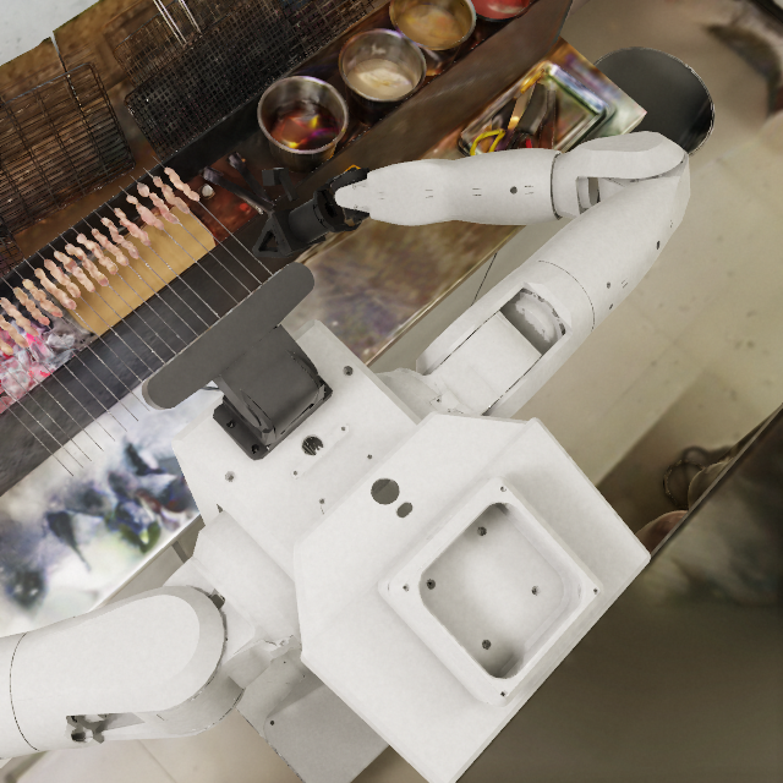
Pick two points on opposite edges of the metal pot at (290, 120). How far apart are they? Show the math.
Physical span ~ 15.7 cm
Opposite edges: (269, 146), (338, 92)
Apparent span = sqrt((338 - 269)**2 + (146 - 92)**2) = 88 px
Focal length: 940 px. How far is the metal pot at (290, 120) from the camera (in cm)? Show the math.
Depth = focal length * physical span / apparent span = 940 * 15.7 / 88 = 167.7 cm
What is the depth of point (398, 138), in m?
1.80
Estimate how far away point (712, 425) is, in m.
2.70
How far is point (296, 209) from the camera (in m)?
1.49
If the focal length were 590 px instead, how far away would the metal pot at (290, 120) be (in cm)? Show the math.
Depth = focal length * physical span / apparent span = 590 * 15.7 / 88 = 105.3 cm
